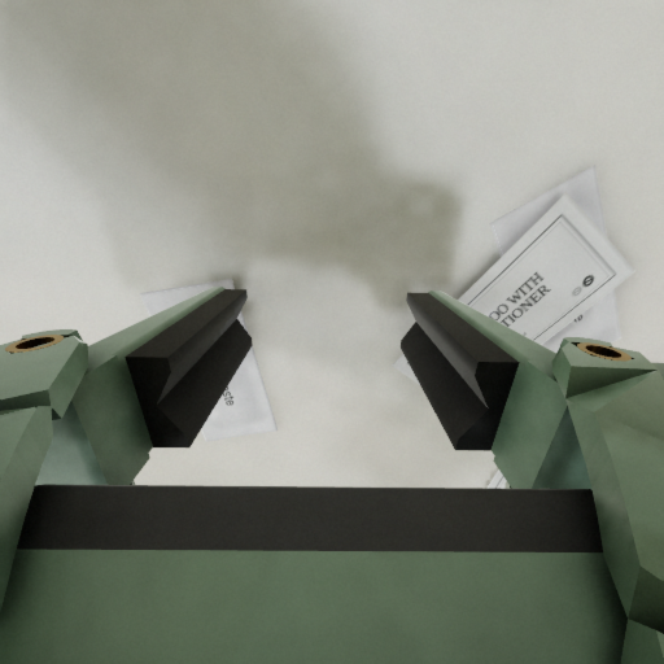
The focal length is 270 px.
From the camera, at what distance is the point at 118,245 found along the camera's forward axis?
0.106 metres

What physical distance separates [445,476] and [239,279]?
0.538ft

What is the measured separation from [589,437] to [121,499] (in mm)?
44

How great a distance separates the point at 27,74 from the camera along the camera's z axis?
85 millimetres

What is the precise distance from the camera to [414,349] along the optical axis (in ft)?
0.294

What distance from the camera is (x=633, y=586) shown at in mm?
15

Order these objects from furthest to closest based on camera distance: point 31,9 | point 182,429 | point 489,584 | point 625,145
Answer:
point 625,145, point 31,9, point 182,429, point 489,584

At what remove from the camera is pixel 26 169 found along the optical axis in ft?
0.312

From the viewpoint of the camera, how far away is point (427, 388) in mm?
74

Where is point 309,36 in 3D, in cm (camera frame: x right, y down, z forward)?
(-0.7, -9.1, 8.4)

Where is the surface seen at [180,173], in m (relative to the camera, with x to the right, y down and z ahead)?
(-0.054, -0.057, 0.097)

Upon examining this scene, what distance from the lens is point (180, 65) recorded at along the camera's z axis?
0.086 m

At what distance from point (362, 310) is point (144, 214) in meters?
0.093

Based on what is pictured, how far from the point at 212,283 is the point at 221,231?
21 mm

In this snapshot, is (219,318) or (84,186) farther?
(84,186)

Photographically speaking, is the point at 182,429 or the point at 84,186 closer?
the point at 182,429

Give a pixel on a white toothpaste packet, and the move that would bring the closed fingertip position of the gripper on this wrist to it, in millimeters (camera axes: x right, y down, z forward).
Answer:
(501,228), offset (70, -35, 7)

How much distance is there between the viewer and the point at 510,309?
11.6 cm
